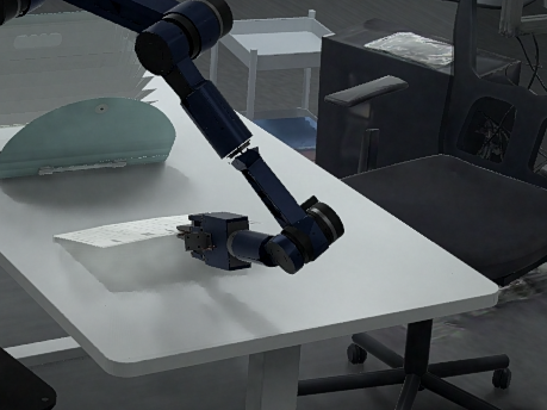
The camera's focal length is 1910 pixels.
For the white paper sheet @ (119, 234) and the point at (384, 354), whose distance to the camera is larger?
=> The point at (384, 354).
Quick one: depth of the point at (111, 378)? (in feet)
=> Approximately 14.6 ft.
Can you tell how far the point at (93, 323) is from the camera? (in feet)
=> Approximately 9.6 ft.
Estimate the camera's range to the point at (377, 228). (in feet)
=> Approximately 11.0 ft.
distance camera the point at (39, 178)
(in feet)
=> Approximately 11.4 ft.
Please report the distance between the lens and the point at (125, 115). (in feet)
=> Approximately 11.2 ft.
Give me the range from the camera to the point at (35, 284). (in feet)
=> Approximately 10.0 ft.
